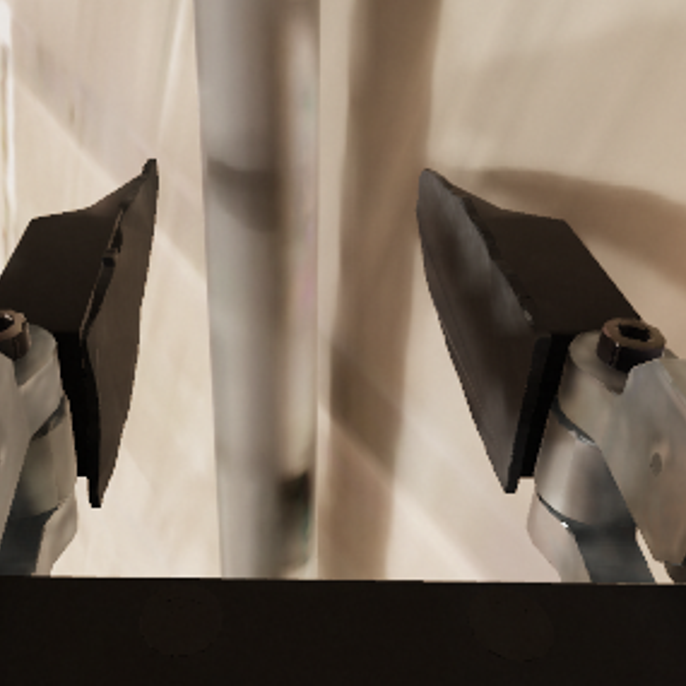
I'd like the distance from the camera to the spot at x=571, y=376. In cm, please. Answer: Looks like 7.5 cm.
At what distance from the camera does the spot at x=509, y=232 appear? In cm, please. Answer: Somewhere near 9.7 cm.
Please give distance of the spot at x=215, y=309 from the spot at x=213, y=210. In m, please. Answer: They're about 0.020 m apart.
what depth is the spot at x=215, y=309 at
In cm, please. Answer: The camera is 14.5 cm from the spot at x=215, y=309.
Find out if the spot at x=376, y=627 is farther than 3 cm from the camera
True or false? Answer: True
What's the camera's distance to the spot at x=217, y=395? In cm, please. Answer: Roughly 15.4 cm from the viewpoint.
